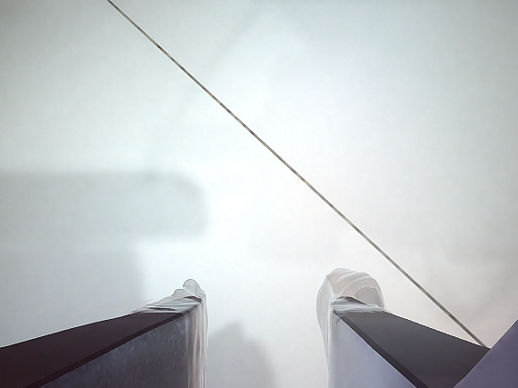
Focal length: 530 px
**Question:** Is the spot at [36, 224] to the gripper's left or to its right? Tell me briefly.
**Answer:** Should be left.

**Question:** How far should you strafe to line up with the spot at [25, 224]? Tell me briefly.
**Answer:** Looks like 8.7 cm to the left.

**Question:** Tell me which way, left or right, the TCP should go for the spot at [193, 23]. Tell me briefly.
**Answer:** Hmm, left.

